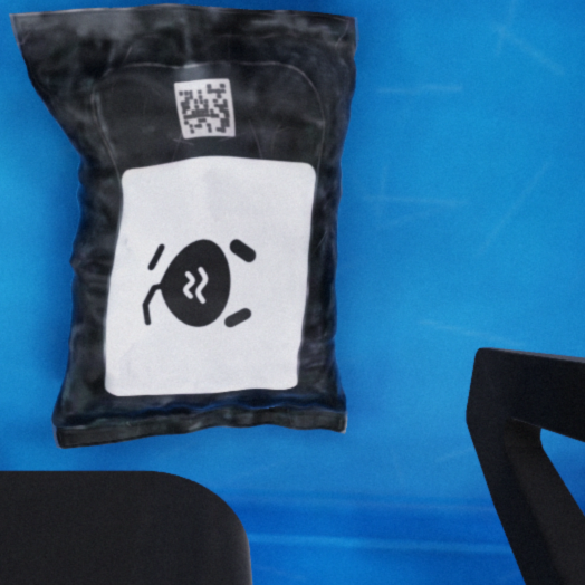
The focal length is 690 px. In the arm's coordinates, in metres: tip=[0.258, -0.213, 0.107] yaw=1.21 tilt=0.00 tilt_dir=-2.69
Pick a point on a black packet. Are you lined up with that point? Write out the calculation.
Black packet: pixel (182, 86)
Where the gripper would land: (207, 269)
Error right in the image ≈ -0.006 m
Error up in the image ≈ 0.045 m
Image right, in the arm's axes = (cos(yaw), sin(yaw)) = (cos(1.21), sin(1.21)) = (0.353, 0.936)
Image up, in the arm's axes = (-sin(yaw), cos(yaw)) = (-0.936, 0.353)
Move = error right · image right + error up · image up = -0.006 · (0.353, 0.936) + 0.045 · (-0.936, 0.353) = (-0.044, 0.010) m
Goal = tip + move = (0.258, -0.213) + (-0.044, 0.010) = (0.214, -0.203) m
Length of the move = √((-0.044)² + 0.010²) = 0.045 m
Lined up (within 0.02 m)? 0.045 ≥ 0.02, so no
